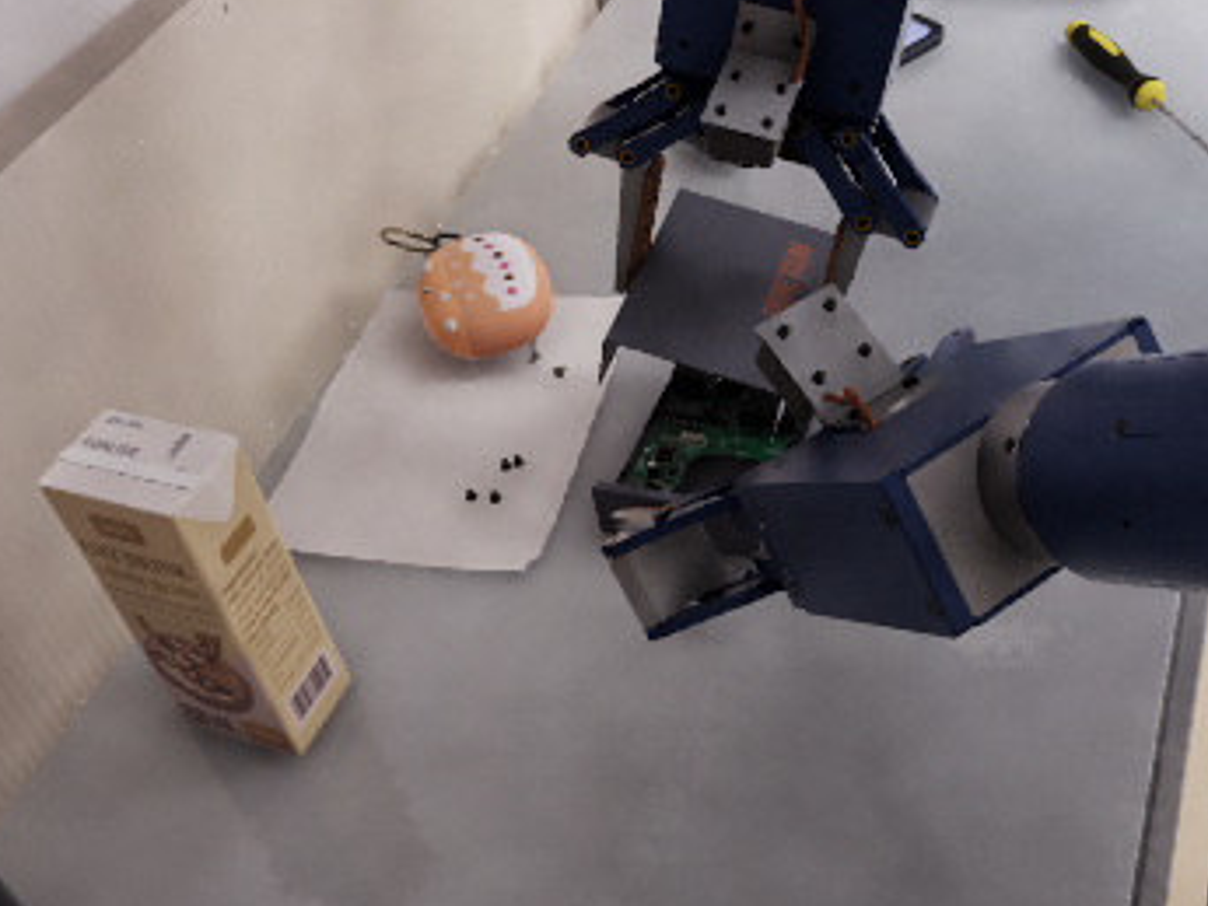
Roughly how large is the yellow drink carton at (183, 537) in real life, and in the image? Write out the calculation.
Actual size ≈ 14.2 cm
Opposite edges: (105, 410), (310, 741)
Size in pixels = √((310 - 105)² + (741 - 410)²) = 389 px
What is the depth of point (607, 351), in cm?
57.2
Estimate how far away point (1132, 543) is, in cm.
28.3
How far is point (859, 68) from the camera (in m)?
0.502
